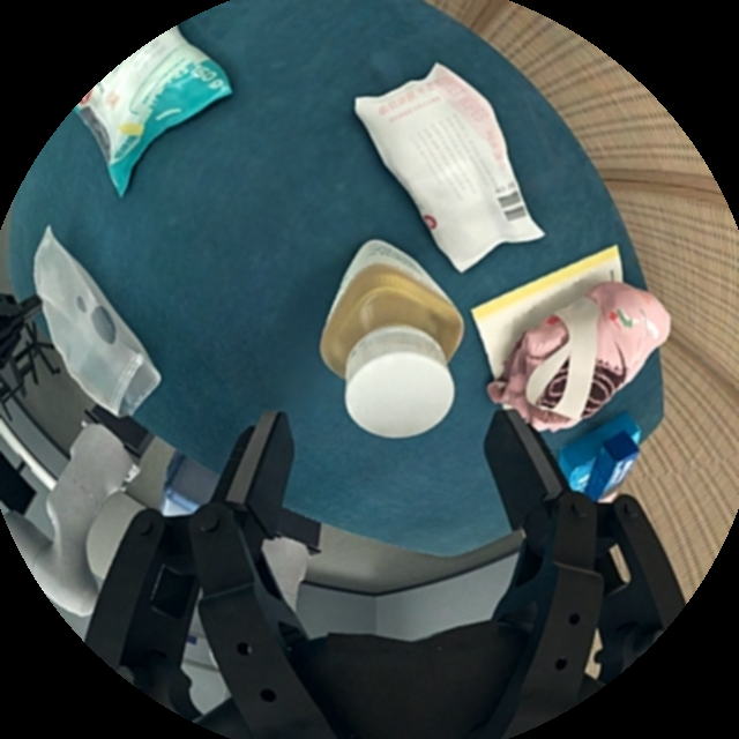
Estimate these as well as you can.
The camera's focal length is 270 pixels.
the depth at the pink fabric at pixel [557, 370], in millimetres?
About 200 millimetres.

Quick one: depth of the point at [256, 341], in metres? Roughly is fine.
Close to 0.27 metres.

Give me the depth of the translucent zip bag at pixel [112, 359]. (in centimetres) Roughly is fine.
Maybe 20 centimetres.

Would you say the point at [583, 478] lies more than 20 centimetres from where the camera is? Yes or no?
yes

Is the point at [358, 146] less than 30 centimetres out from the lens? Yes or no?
yes

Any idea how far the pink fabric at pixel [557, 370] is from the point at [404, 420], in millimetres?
Close to 188 millimetres.

